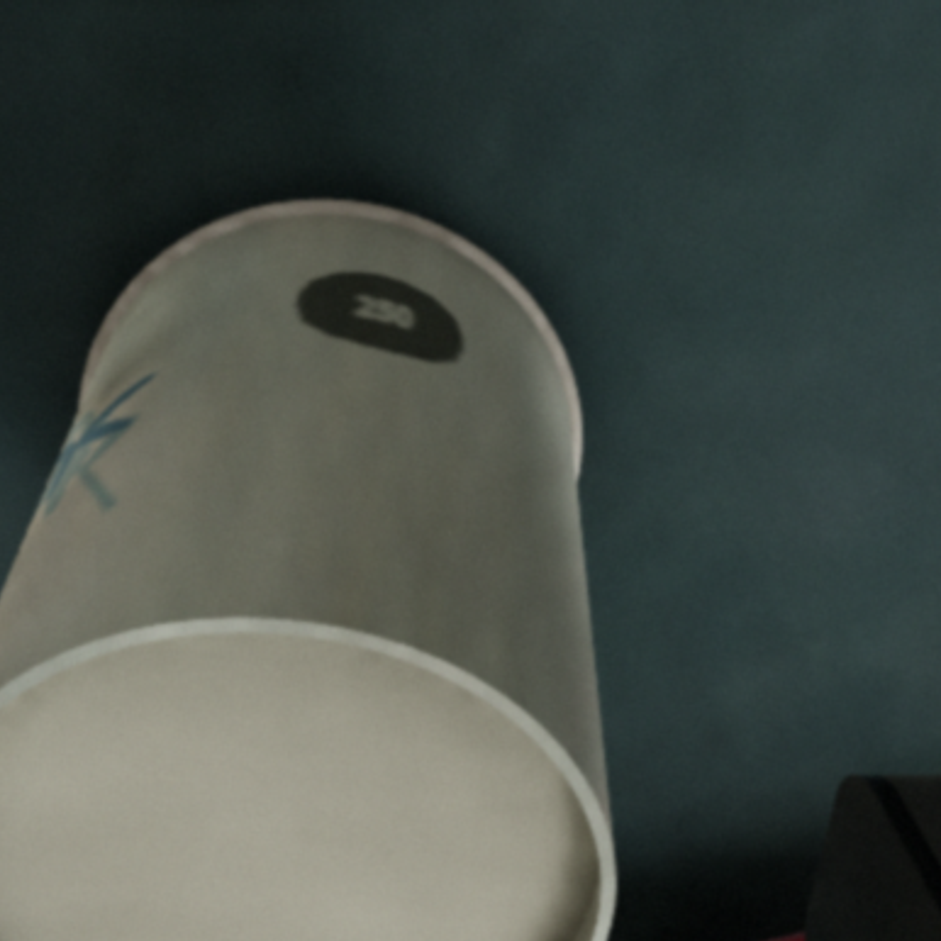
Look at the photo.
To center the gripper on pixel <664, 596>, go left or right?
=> Hmm, right.
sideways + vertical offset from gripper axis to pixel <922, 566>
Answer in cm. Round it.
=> You'd move 9 centimeters right and 2 centimeters down.
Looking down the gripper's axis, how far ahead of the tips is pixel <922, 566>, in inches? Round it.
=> 3 inches along the approach axis.
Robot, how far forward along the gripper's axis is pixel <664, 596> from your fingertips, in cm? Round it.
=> Something like 7 centimeters.
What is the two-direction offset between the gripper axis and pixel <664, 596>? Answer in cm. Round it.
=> It's 5 centimeters right and 3 centimeters down in the gripper's frame.
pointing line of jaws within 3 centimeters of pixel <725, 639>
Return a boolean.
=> false
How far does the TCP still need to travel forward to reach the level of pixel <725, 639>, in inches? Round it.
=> Around 3 inches to go.
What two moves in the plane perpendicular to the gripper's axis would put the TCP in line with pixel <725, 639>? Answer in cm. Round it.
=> Go 6 centimeters right and 4 centimeters down.
